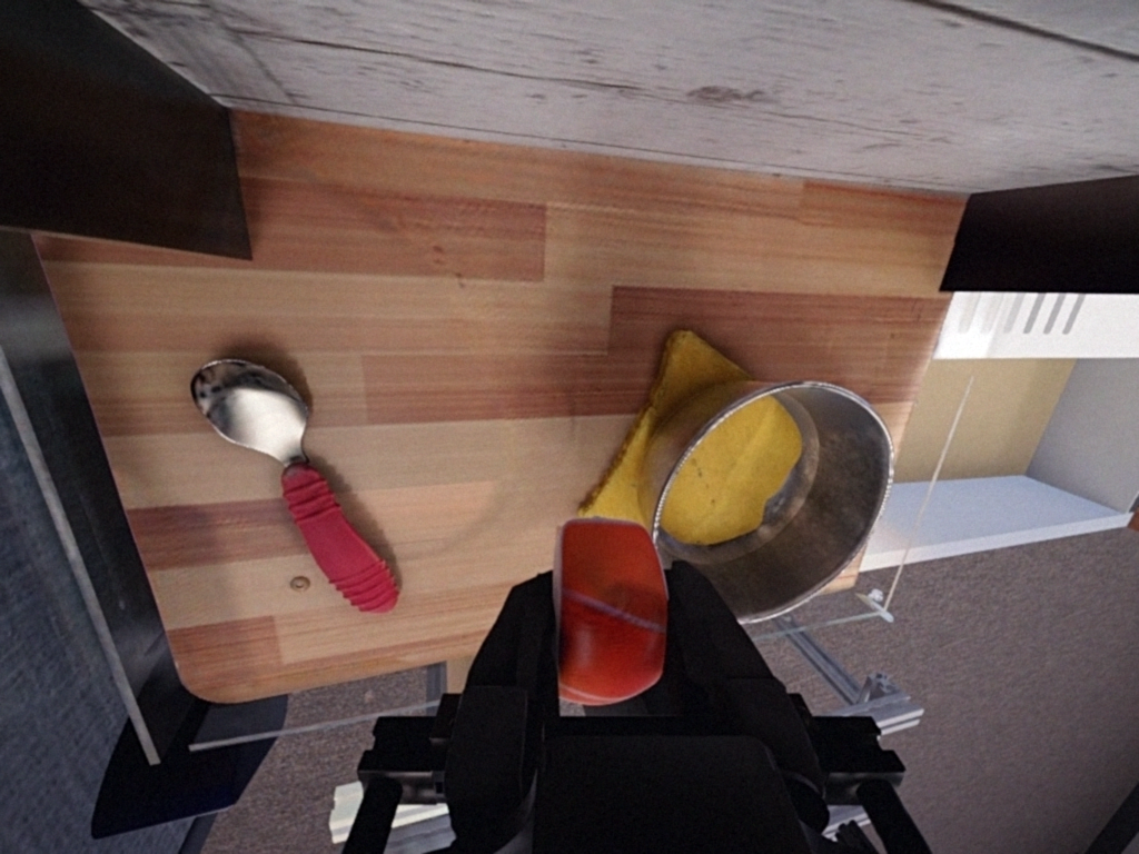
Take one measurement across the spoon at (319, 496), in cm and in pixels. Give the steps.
True span ~ 12.3 cm
Edge pixels: (217, 360), (397, 600)
Apparent span = sqrt((397 - 217)**2 + (600 - 360)**2) = 300 px
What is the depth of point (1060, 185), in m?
0.193
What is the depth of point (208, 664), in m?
0.203
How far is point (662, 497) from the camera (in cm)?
17.0
